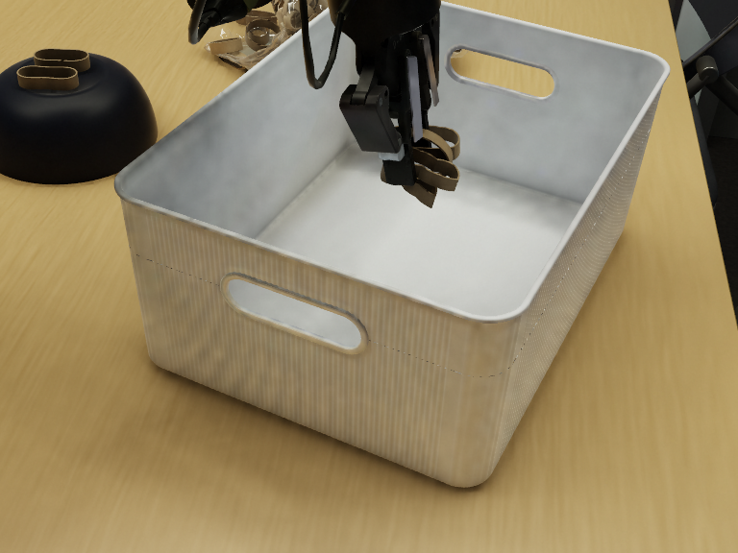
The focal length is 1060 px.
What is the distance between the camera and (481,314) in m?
0.848

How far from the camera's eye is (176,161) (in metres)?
0.758

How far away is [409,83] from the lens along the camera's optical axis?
2.382 feet

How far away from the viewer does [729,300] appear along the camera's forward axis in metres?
0.880

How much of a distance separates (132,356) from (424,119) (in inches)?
11.10

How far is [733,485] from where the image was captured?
72.6 cm

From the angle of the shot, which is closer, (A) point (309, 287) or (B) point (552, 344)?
(A) point (309, 287)

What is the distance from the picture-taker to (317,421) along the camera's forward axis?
0.737 meters

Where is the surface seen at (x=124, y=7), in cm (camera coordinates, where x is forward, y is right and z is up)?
(126.6, -29.2, 32.2)

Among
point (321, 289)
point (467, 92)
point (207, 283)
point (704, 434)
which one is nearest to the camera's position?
point (321, 289)

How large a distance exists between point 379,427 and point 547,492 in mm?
121

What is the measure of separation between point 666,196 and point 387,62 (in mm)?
401

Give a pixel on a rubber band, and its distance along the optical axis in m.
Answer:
(29, 81), 0.965 m

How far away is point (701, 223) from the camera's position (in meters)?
0.965

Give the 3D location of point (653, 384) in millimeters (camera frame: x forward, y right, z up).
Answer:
(799, 214, -81)

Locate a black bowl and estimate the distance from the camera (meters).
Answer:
[25,137], 0.954 meters

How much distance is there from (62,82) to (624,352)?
21.68 inches

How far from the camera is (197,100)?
1101 millimetres

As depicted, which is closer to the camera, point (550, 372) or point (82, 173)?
point (550, 372)
